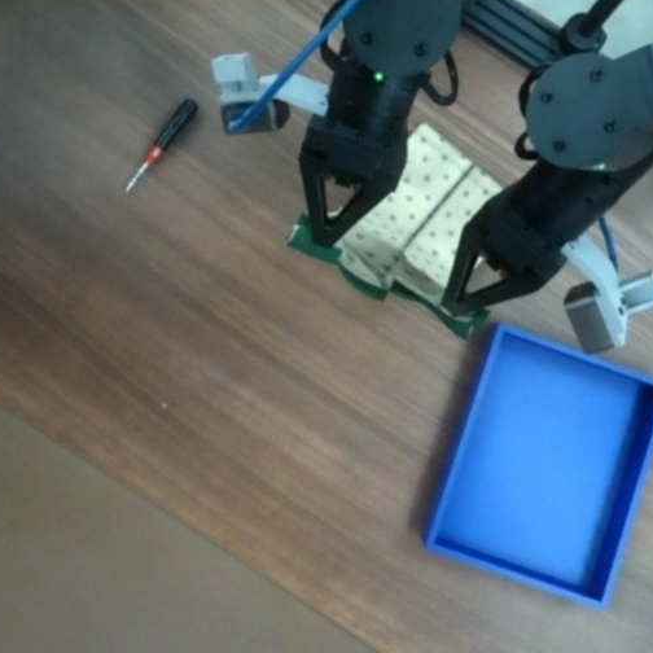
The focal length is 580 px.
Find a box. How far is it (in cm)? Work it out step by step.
Location: (522, 486)
Edge pixels: (453, 433), (639, 495)
Apparent size = √((639 - 453)² + (495 - 433)²) = 196 px
Real size ≈ 23.8 cm
Depth = focal length × real size / apparent size = 580 × 23.8 / 196 = 70.4 cm
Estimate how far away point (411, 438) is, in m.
0.739
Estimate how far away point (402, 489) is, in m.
0.734
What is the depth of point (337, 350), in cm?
74.3
